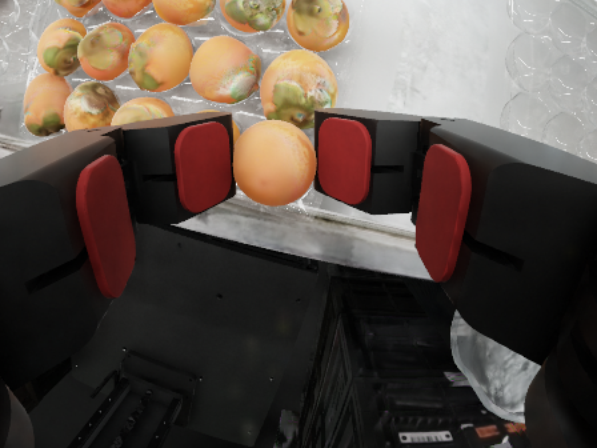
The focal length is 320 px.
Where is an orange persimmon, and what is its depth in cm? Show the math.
Position in the image: (277, 155)
Endpoints: (275, 120), (275, 206)
Size in the image = 206 - 120 = 86 px
True size ~ 3.8 cm
Distance from the camera = focal length * true size / size in the image = 320 * 3.8 / 86 = 14.1 cm
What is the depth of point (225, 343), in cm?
59.0
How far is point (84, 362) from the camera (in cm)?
65.3
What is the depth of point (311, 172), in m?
0.139
